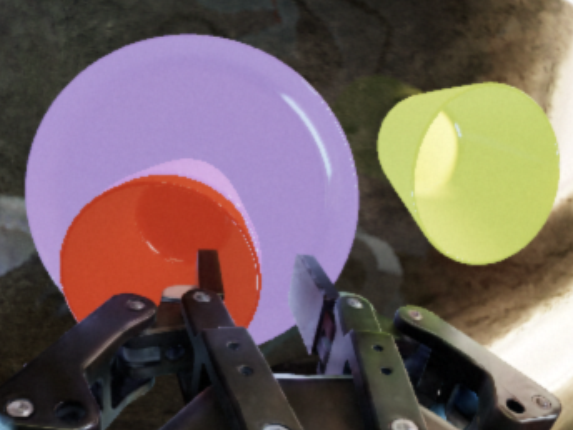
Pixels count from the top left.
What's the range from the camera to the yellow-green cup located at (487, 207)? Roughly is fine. About 9 inches.
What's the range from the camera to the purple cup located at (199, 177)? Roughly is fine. About 7 inches.
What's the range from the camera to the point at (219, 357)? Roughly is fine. About 4 inches.
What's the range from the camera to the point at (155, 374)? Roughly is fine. About 5 inches.
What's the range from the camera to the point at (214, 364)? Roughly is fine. About 3 inches.
